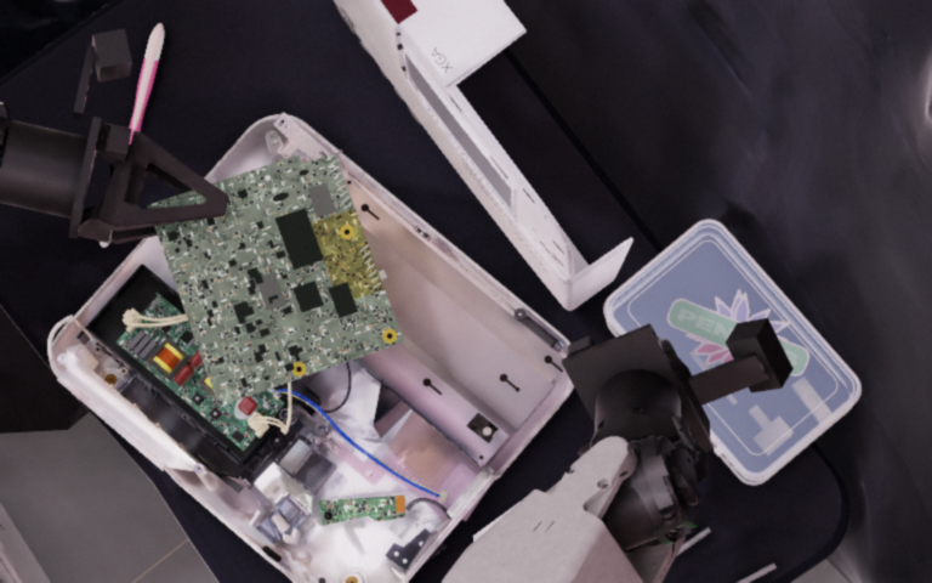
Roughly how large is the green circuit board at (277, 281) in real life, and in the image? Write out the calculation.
True span ≈ 14.6 cm
Edge pixels: (239, 174), (311, 373)
Span in the image = √((311 − 239)² + (373 − 174)²) = 212 px
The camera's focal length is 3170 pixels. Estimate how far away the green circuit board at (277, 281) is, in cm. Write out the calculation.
Distance = focal length × true span ÷ span in the image = 3170 × 14.6 ÷ 212 = 218.3 cm
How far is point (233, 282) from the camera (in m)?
2.170
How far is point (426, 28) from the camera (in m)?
2.085
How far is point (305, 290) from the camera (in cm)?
217.4
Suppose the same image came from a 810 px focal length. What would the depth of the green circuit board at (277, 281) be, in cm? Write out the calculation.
Distance = focal length × true span ÷ span in the image = 810 × 14.6 ÷ 212 = 55.8 cm
